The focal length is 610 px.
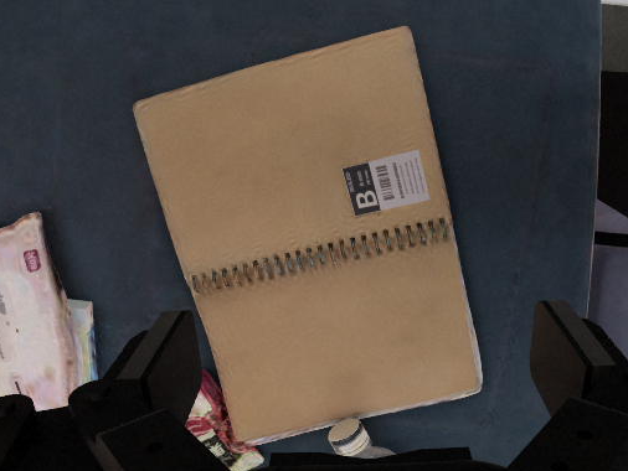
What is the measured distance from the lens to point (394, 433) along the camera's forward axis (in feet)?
1.66

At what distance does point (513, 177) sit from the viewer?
0.44 meters

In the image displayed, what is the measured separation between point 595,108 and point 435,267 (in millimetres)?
175

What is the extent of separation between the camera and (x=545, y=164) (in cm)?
43.5

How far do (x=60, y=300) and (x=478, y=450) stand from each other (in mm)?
384

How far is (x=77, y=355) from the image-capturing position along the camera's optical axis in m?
0.47

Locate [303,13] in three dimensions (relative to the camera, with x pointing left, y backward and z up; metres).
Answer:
(0.010, -0.418, 0.161)

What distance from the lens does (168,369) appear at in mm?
126

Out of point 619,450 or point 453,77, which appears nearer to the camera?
point 619,450

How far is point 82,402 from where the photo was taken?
0.339ft

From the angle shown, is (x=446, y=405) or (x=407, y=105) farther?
(x=446, y=405)

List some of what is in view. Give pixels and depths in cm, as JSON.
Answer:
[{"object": "brown spiral notebook", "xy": [293, 150], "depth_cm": 44.2}]

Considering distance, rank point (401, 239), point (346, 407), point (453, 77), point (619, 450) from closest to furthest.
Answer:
point (619, 450), point (453, 77), point (401, 239), point (346, 407)

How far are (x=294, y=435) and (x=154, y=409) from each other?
42.3 cm

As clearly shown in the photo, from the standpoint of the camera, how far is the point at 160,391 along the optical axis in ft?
0.40

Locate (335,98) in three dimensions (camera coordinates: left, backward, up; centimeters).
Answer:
(-1.5, -43.1, 9.9)

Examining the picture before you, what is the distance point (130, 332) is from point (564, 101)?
39.5 centimetres

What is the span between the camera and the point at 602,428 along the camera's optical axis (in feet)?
0.25
